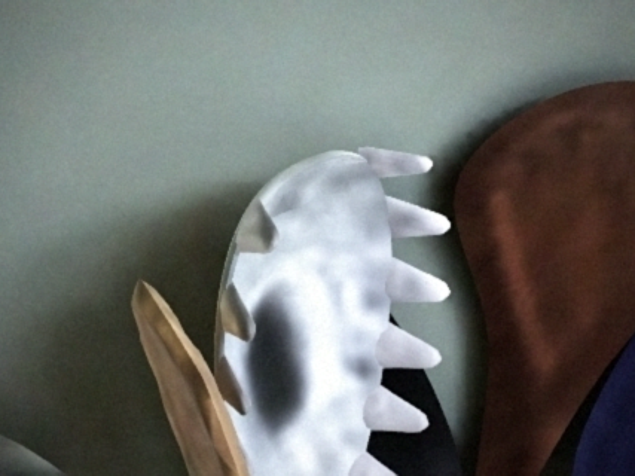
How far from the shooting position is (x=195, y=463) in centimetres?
44.1

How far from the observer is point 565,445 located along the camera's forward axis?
521 mm

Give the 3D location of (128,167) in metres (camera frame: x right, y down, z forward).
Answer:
(-0.038, -0.014, 0.449)

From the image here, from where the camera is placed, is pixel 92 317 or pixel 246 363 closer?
pixel 246 363

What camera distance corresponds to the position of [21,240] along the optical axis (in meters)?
0.455

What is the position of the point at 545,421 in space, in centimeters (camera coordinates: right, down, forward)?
(5.1, 4.2, 50.2)

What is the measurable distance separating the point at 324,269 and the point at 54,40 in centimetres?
7.1

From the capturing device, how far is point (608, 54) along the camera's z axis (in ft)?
1.490

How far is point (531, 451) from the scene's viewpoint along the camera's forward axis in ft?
1.661

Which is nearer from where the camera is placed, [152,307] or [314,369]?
[152,307]

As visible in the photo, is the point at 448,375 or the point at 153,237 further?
the point at 448,375

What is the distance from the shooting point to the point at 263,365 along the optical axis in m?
0.447

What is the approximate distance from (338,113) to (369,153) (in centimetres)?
2.7

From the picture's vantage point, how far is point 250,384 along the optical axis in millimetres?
444

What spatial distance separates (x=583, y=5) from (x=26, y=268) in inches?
4.98

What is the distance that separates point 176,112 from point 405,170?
0.050 m

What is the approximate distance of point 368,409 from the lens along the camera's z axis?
0.460 meters
